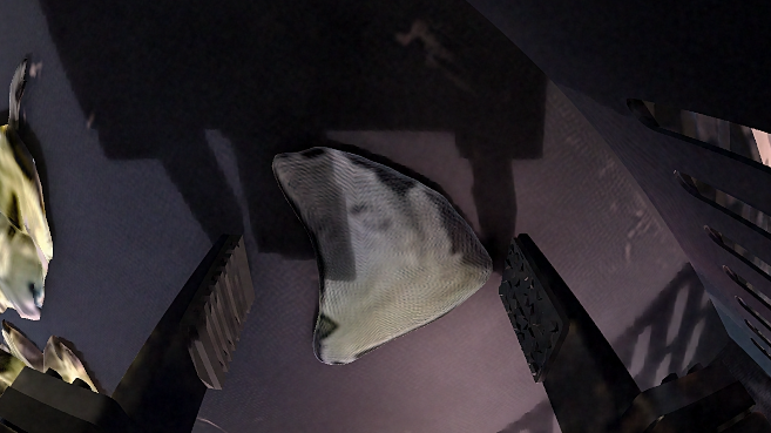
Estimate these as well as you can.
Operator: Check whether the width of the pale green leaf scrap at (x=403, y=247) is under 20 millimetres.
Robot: No.
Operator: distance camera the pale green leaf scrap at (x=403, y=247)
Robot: 10.8 centimetres.
